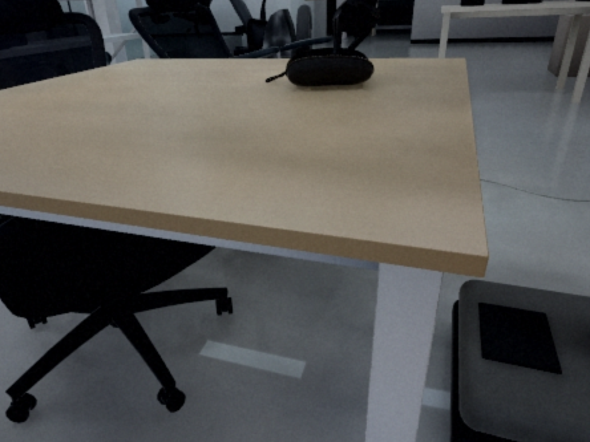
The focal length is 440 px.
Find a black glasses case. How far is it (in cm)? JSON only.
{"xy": [318, 74], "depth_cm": 81.6}
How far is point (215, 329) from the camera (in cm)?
135.8
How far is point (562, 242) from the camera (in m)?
1.718
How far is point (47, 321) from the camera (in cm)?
140.9
